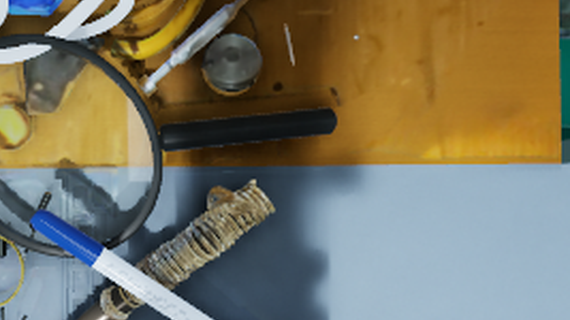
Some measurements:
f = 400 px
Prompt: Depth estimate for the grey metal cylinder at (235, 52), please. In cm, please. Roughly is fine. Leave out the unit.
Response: 18

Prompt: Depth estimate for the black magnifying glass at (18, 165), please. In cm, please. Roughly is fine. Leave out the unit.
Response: 14

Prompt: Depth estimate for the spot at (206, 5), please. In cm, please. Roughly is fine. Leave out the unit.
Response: 19

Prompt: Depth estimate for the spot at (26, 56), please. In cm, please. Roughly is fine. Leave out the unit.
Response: 14

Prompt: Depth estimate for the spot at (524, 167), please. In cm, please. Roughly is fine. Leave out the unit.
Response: 22

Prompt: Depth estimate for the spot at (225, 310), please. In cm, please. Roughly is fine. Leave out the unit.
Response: 18

